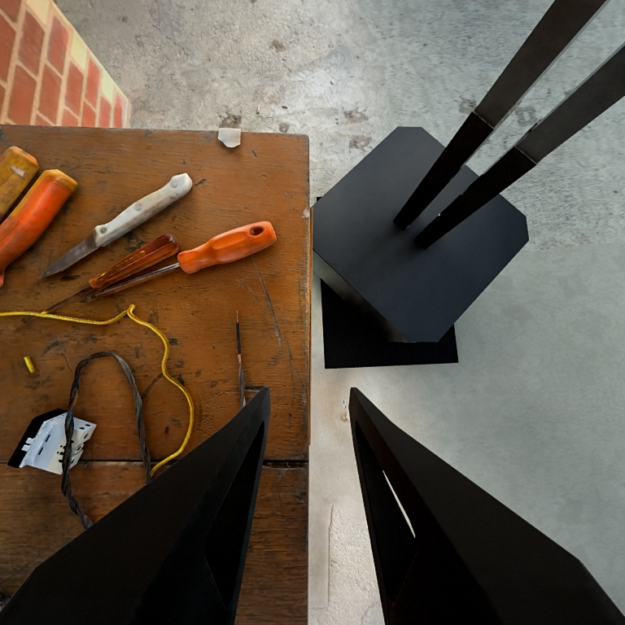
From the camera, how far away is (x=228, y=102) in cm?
106.6

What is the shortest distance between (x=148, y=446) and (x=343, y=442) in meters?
0.830

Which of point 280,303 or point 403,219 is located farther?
point 403,219

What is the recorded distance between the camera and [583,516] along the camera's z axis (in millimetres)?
840

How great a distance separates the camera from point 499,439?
874mm

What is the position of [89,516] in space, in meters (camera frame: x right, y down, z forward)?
(-0.200, 0.182, 0.189)

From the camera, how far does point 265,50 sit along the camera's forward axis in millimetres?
1109

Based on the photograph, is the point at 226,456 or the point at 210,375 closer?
the point at 226,456

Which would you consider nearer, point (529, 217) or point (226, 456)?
point (226, 456)

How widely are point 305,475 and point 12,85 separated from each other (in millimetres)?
1298

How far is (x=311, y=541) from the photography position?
0.815 metres

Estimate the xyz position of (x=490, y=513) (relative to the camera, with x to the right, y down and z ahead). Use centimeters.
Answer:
(3.4, 3.8, 4.0)

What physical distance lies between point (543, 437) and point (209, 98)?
2190 millimetres

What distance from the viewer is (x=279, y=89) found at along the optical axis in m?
1.081

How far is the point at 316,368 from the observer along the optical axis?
0.901 m

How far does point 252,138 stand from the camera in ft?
0.772

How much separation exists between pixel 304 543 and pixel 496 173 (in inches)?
25.00
